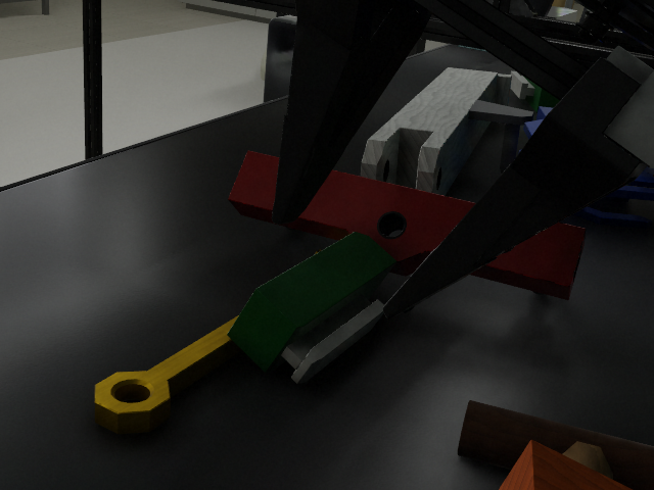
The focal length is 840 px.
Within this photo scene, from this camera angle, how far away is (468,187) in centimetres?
44.1

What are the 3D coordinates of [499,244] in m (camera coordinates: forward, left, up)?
(0.219, -0.045, 0.000)

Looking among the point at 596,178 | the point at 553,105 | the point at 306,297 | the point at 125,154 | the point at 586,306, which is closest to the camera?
the point at 596,178

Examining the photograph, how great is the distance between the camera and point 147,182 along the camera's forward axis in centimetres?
40.1

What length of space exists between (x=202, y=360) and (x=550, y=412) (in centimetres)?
10.6

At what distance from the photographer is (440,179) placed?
1.297ft

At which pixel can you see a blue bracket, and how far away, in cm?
(626, 221), 40.6 cm

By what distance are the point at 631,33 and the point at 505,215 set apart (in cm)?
6.1

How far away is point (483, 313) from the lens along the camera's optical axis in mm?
309

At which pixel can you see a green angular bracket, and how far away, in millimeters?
(287,306), 249 millimeters

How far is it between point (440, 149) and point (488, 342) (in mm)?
120

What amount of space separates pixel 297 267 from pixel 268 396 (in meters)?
0.042

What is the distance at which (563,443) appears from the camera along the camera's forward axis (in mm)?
216

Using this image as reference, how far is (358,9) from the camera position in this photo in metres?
0.218

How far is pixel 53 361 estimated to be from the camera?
0.252 metres

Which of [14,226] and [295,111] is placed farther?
[14,226]

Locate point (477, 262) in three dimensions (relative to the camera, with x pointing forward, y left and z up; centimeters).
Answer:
(22.3, -4.0, -0.5)

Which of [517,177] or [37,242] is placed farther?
[37,242]

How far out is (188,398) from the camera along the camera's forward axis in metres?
0.242
